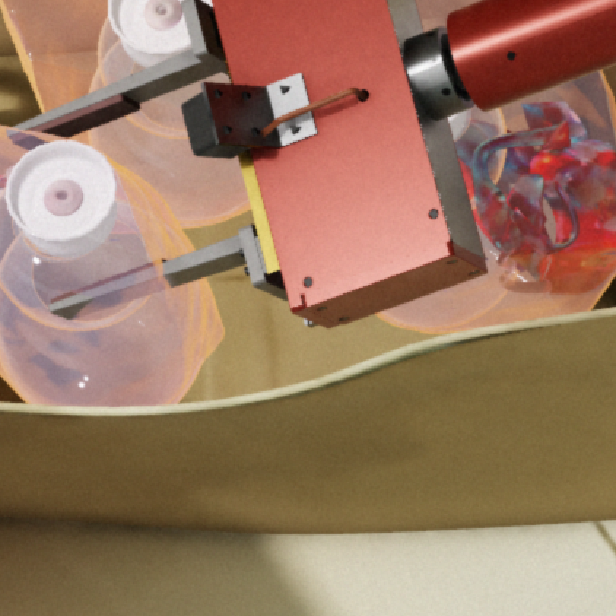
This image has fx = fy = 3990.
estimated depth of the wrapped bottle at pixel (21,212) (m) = 1.66
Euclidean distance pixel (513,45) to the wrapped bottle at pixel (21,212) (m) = 0.22
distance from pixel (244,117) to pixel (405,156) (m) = 0.07
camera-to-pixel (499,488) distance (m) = 1.79
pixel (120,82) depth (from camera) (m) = 1.69
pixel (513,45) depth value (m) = 1.61
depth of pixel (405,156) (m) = 1.62
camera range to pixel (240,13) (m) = 1.66
